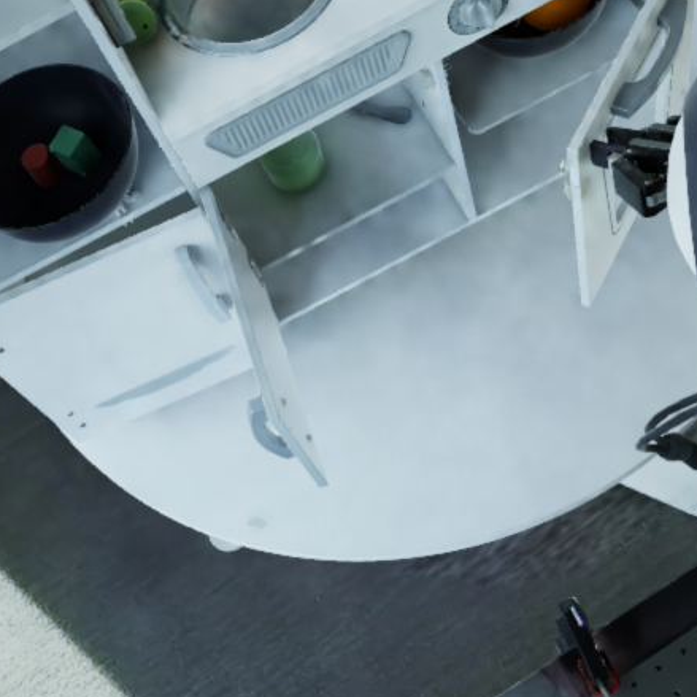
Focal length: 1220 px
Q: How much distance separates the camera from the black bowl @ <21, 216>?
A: Approx. 110.1 cm.
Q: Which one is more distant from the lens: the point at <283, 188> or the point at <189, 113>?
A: The point at <283, 188>.
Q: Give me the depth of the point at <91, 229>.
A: Approx. 105.7 cm.
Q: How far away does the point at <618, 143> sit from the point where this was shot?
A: Approx. 105.1 cm.
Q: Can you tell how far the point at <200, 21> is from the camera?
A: Approx. 109.9 cm.
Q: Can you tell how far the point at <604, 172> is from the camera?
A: Approx. 112.4 cm.
